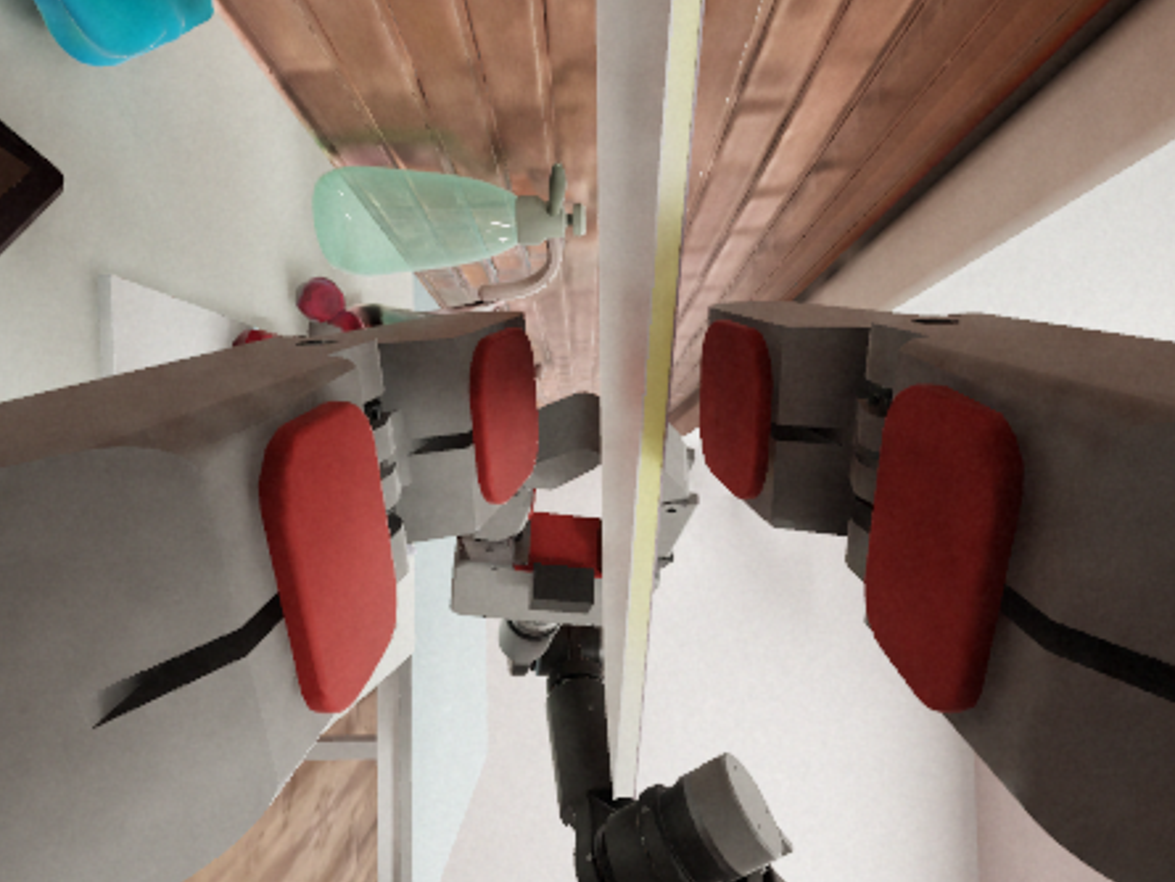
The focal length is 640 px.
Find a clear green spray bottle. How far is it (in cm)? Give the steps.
Position in the image: (368, 238)
Edge pixels: (314, 221), (514, 221)
Span in pixels = 514 - 314 = 200 px
True span ~ 19.9 cm
Distance from the camera = focal length * true span / span in pixels = 640 * 19.9 / 200 = 63.7 cm
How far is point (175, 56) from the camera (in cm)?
43.3
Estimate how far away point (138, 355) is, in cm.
38.0
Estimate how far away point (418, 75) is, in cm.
57.4
